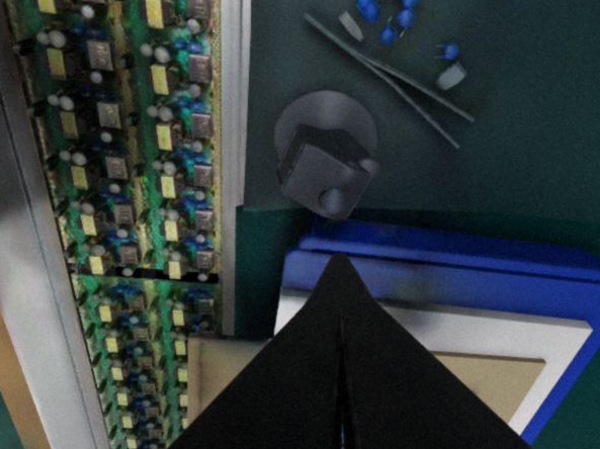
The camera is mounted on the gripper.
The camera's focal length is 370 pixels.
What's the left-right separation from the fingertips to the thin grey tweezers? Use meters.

Approximately 0.017m right.

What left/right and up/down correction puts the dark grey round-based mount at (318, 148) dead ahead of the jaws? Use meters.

Translate 0.008m left and 0.019m up.

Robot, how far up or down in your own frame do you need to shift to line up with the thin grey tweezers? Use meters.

Approximately 0.048m up.

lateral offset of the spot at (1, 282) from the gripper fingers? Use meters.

Close to 0.220m left.

